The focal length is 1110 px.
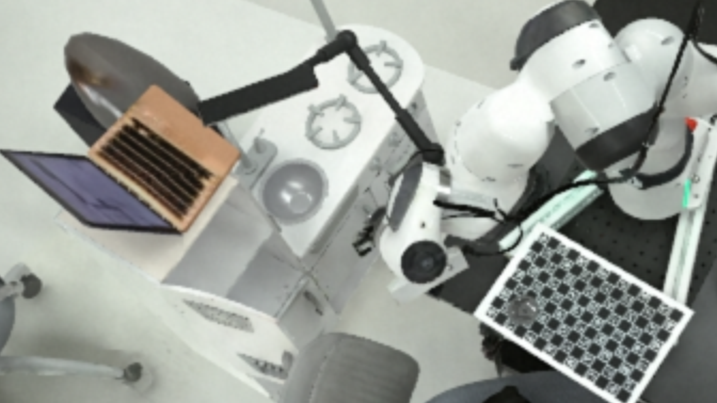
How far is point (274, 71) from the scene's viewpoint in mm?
3251

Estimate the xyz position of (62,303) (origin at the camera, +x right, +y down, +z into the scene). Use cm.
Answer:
(-80.4, 27.9, 306.0)

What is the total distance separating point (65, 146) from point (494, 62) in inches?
50.35

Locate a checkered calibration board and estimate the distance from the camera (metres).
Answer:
(632, 325), 1.815 metres

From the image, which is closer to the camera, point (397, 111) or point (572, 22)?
point (572, 22)

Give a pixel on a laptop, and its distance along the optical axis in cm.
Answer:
[146,152], 216.6 cm

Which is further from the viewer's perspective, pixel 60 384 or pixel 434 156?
pixel 60 384

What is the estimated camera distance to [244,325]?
6.630 feet

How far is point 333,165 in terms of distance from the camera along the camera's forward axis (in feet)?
8.246

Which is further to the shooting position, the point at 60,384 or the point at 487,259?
the point at 60,384

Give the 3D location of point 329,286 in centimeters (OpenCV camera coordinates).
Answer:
(-6.8, 20.1, 262.6)

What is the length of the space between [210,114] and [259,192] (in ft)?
3.164

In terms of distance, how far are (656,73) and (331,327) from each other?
1532mm

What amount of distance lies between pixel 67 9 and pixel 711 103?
2.477 m

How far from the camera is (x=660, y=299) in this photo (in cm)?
182.1

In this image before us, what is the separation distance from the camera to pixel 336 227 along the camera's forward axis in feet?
8.260

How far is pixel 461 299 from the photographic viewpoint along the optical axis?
1964 millimetres

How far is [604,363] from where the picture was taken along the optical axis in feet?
5.909

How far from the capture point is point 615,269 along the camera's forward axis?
186.2 cm
